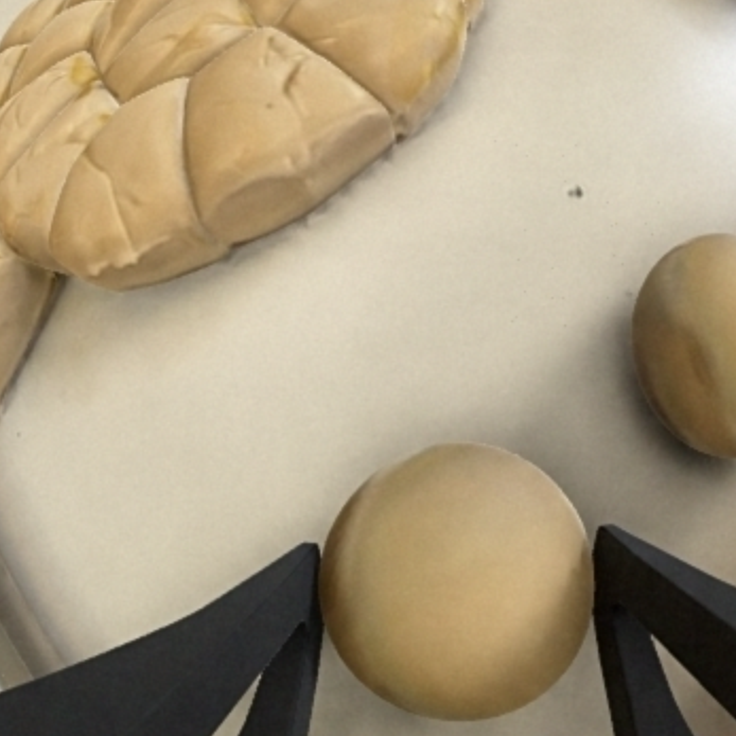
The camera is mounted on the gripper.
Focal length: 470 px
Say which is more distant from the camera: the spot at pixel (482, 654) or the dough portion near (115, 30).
The dough portion near (115, 30).

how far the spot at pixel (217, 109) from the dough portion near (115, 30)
8.3 centimetres.

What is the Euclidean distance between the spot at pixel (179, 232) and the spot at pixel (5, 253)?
6.6 centimetres.

